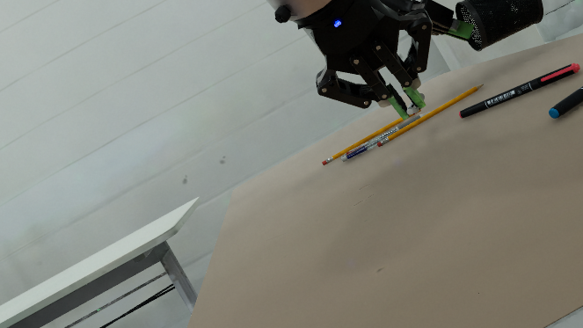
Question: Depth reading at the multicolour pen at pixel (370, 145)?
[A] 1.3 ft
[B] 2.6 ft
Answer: B

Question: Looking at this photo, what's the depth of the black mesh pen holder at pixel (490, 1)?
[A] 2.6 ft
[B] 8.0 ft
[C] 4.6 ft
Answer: A

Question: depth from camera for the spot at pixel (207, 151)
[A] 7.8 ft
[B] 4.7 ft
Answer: A

